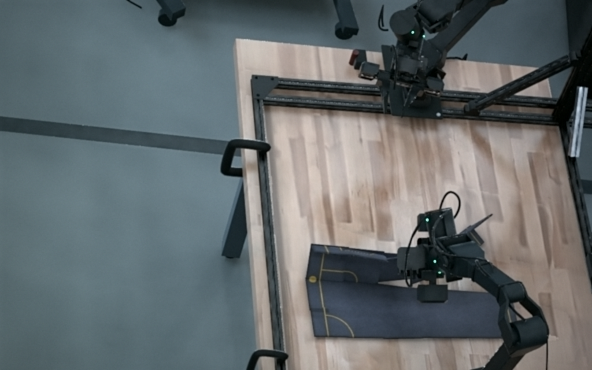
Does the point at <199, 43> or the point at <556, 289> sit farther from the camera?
The point at <199, 43>, it's more distant.
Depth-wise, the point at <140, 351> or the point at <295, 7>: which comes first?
Pretty sure it's the point at <140, 351>.
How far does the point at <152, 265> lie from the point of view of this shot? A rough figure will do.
About 5.4 metres from the camera.
